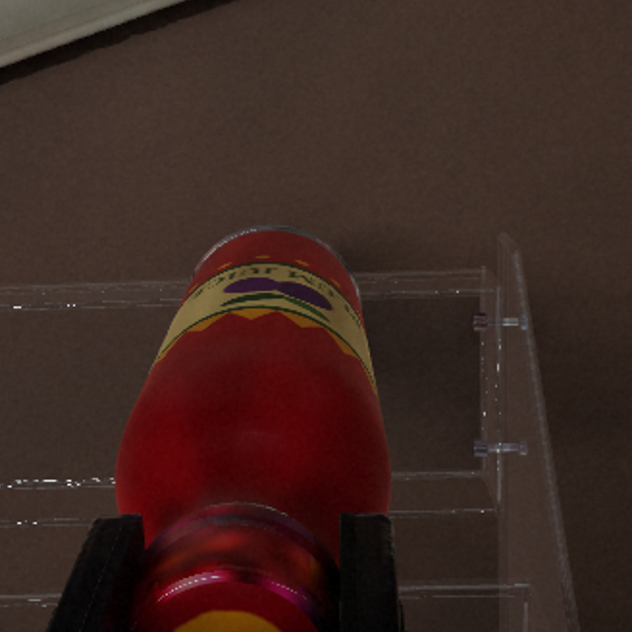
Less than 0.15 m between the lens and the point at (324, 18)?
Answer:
no
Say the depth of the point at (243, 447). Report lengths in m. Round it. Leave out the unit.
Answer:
0.17
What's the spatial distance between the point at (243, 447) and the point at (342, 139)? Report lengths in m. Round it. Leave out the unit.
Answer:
0.21
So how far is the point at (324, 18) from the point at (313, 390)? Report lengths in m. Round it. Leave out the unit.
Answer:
0.20
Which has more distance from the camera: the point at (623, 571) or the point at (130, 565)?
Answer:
point at (623, 571)
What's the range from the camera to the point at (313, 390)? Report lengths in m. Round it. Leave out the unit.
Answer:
0.19
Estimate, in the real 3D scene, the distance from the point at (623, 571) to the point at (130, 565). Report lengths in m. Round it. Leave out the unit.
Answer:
0.30
